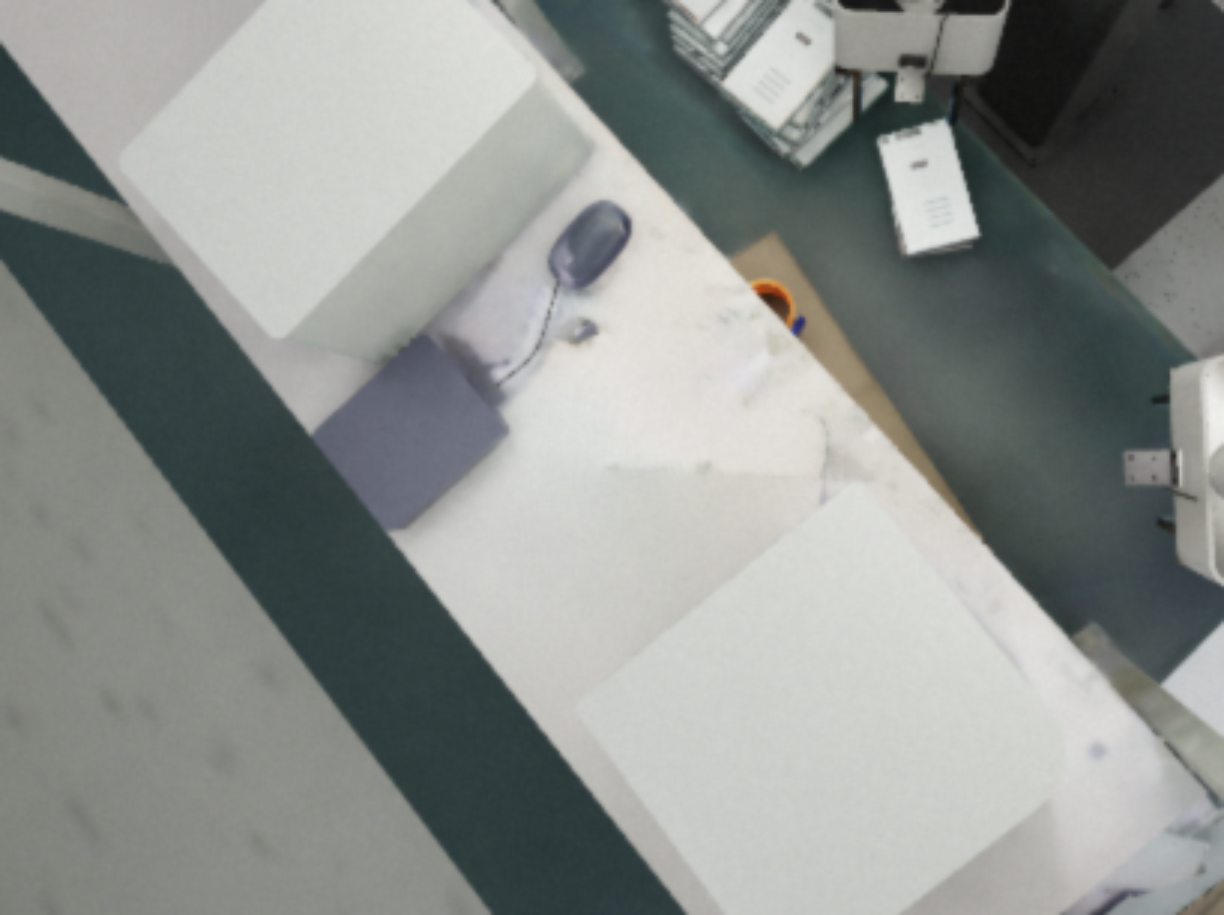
<question>I'd like the distance from the camera to the white case at (806, 731).</question>
<answer>Approx. 78.7 cm.</answer>
<question>From this photo, how wide is the white case at (806, 731)?</question>
<answer>Approx. 26.9 cm.</answer>
